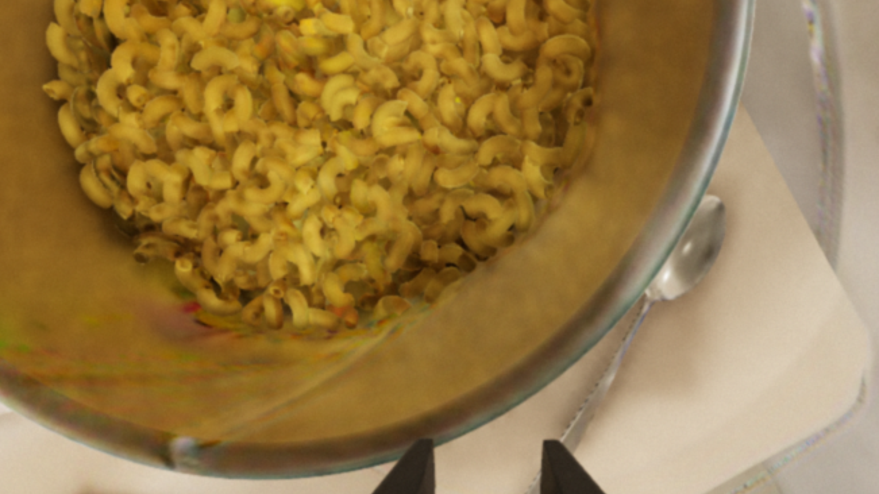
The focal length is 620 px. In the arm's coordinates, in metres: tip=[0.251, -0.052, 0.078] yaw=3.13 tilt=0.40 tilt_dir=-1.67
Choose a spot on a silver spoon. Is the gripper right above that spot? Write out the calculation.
Silver spoon: pixel (698, 258)
Spot straight below the gripper: (472, 350)
Gap right in the picture ≈ 0.088 m
Gap up in the picture ≈ 0.036 m
Picture right, in the arm's axes = (cos(yaw), sin(yaw)) = (cos(3.13), sin(3.13)) = (-1.000, 0.012)
Picture up, in the arm's axes = (-sin(yaw), cos(yaw)) = (-0.012, -1.000)
Move = gap right × picture right + gap up × picture up = 0.088 × (-1.000, 0.012) + 0.036 × (-0.012, -1.000) = (-0.088, -0.035) m
Target = tip + move = (0.251, -0.052) + (-0.088, -0.035) = (0.163, -0.087) m
Distance to move = √((-0.088)² + (-0.035)²) = 0.095 m
Lined up (within 0.02 m)? 0.095 ≥ 0.02, so no
